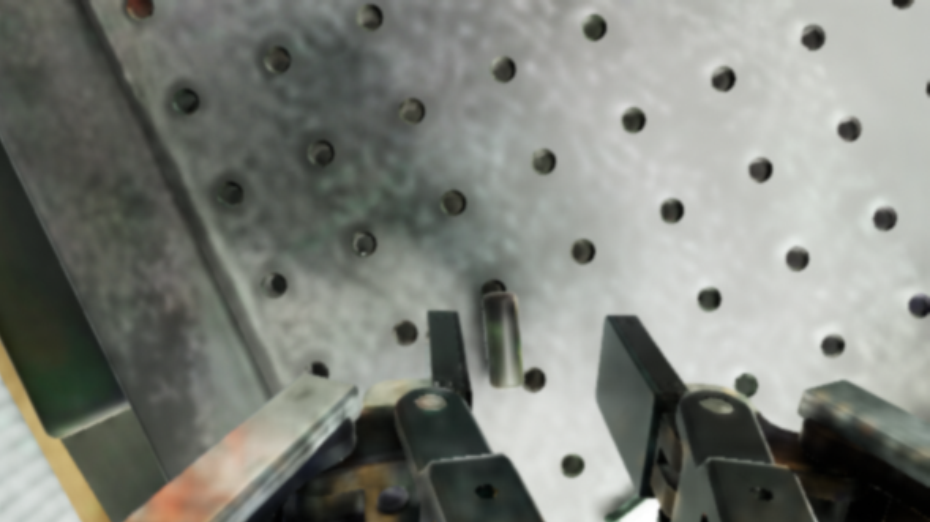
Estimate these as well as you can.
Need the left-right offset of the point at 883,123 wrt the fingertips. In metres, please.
Right by 0.097m
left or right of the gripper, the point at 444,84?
Left
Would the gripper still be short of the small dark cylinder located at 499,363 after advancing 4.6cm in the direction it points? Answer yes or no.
No
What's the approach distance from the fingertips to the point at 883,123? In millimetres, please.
49mm
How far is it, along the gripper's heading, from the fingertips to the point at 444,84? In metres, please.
0.051m
